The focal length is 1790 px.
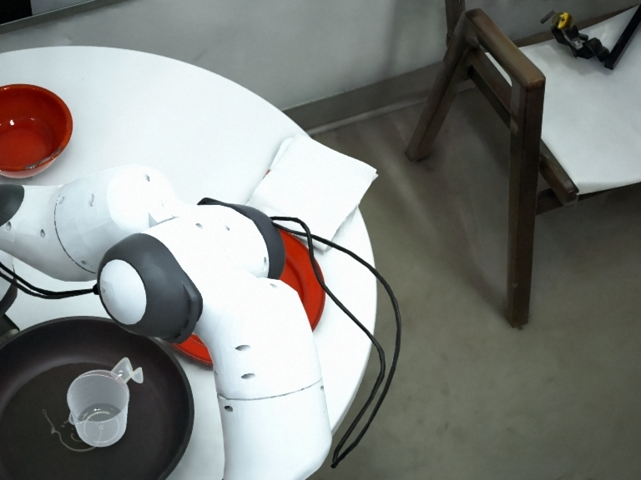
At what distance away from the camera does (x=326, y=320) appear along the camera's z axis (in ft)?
8.489

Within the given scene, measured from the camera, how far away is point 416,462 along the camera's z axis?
328.8cm

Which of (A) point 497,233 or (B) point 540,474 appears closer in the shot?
(B) point 540,474

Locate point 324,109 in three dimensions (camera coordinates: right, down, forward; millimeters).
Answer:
(8, -269, 3687)

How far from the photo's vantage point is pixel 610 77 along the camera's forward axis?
3.343 metres

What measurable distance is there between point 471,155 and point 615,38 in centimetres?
44.9

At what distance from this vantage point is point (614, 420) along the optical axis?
3.357 metres

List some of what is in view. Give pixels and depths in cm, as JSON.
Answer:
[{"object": "armchair", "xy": [546, 99], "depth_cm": 329.8}, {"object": "clear plastic measuring cup", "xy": [111, 419], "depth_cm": 237.1}]

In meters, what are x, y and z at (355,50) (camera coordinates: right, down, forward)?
(0.069, -0.380, 3.577)

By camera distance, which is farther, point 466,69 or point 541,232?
point 541,232

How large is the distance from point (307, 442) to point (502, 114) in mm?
1568

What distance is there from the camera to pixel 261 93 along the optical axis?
356.8cm

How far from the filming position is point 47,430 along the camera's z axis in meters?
2.455

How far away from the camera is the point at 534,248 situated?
3.580 m

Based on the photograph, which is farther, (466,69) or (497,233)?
(497,233)

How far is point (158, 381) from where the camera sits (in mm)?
2496

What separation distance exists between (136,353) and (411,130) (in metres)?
1.368

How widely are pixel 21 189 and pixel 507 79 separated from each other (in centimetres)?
152.4
